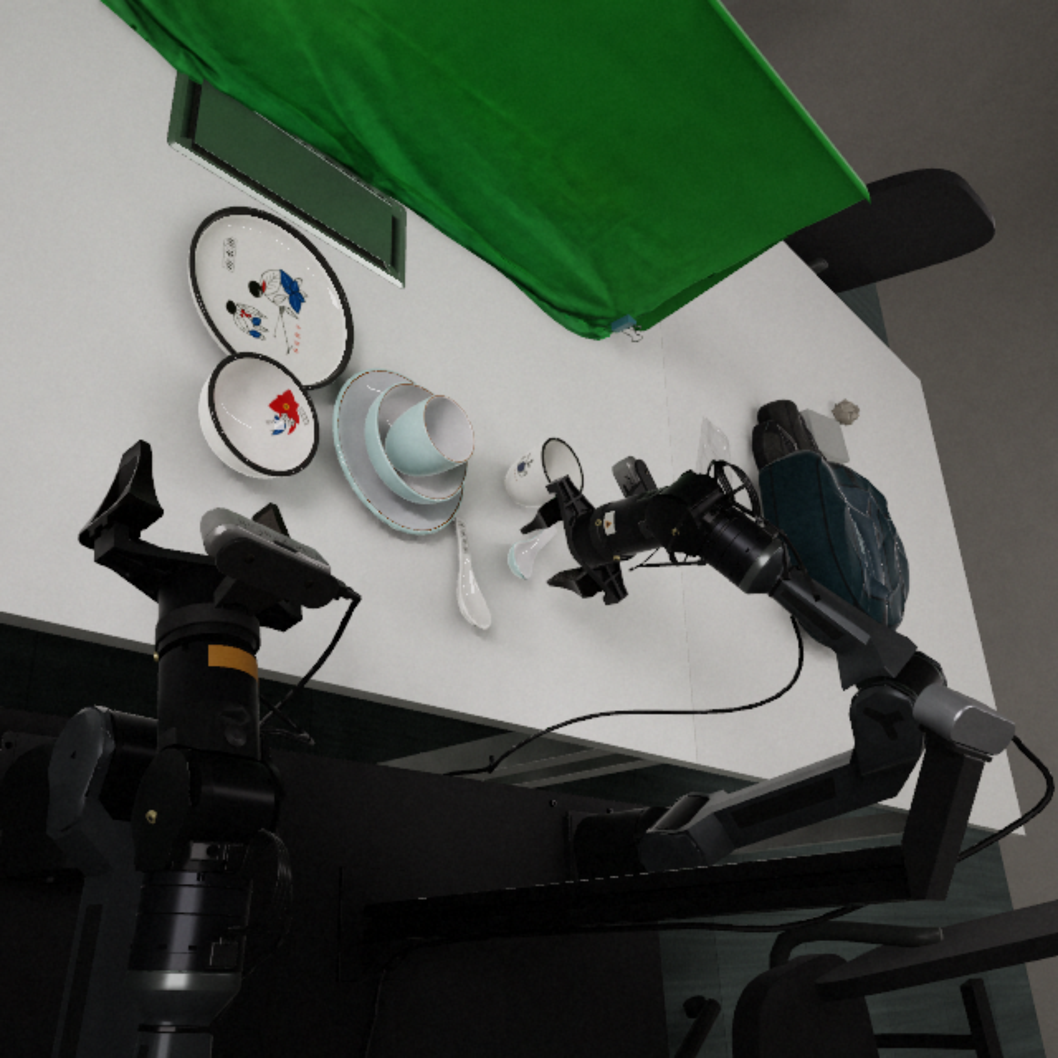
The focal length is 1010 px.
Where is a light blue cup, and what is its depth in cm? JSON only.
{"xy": [447, 437], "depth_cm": 104.7}
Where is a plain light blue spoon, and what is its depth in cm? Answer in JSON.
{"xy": [529, 549], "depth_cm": 117.9}
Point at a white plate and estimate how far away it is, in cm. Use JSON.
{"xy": [255, 296], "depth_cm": 95.7}
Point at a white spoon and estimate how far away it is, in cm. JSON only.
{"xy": [473, 594], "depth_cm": 107.5}
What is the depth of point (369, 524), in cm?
99.9
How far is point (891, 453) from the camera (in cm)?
241.9
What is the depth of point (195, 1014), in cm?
50.7
